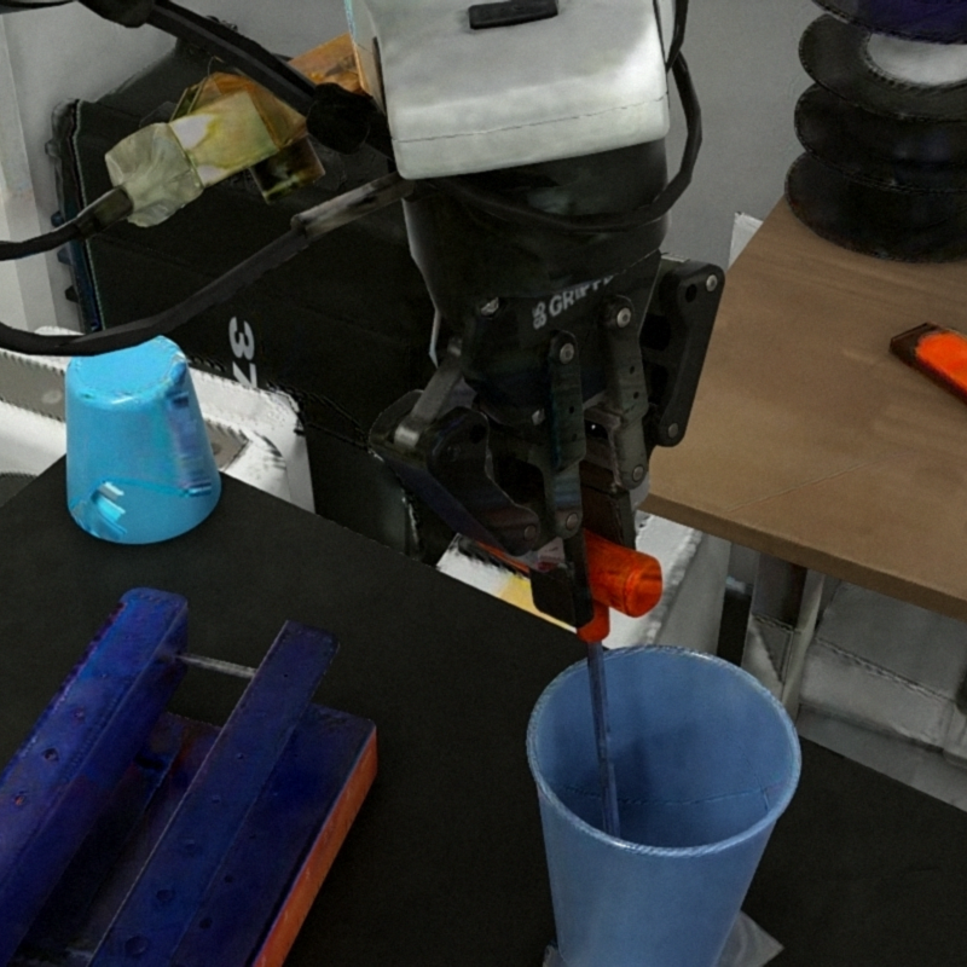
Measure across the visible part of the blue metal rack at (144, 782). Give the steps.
Actual size ~ 12.8 cm
Edge pixels: (25, 738), (300, 926)
Apparent size = sqrt((300 - 25)**2 + (926 - 738)**2) = 333 px
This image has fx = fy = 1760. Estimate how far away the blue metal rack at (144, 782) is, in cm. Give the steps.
Depth = focal length * actual size / apparent size = 1760 * 12.8 / 333 = 67.7 cm
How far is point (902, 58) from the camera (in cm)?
138.6
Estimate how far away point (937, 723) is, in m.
1.668
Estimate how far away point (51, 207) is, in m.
2.020
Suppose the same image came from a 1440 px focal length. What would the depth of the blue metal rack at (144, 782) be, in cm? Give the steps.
Depth = focal length * actual size / apparent size = 1440 * 12.8 / 333 = 55.4 cm
